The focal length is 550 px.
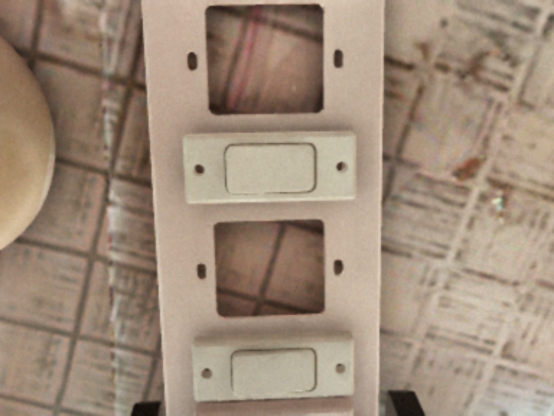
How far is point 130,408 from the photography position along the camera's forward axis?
224 millimetres

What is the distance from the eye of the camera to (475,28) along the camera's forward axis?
194mm

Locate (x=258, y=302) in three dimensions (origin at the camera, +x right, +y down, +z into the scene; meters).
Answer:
(-0.007, 0.037, 0.216)

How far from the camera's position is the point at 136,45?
0.190 meters

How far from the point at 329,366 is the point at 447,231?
0.070 m

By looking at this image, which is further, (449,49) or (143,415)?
(449,49)

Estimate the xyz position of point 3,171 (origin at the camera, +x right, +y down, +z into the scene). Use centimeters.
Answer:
(-7.8, -1.0, 15.5)

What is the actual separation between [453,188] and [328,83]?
6.6cm

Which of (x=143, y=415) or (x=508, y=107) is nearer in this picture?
(x=143, y=415)

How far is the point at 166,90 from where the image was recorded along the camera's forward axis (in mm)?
179

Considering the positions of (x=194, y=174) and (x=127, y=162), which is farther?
(x=127, y=162)

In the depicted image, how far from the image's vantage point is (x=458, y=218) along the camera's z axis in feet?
0.694

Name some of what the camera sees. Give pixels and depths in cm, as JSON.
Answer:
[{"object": "white switch module", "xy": [282, 373], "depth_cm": 19.0}, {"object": "clear tape roll", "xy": [0, 208], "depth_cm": 15.9}]

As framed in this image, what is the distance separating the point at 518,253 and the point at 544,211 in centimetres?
1.9

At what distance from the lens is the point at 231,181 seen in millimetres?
176

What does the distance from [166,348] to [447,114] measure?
133mm

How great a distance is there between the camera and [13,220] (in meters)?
0.176

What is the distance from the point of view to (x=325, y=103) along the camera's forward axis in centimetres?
18.2
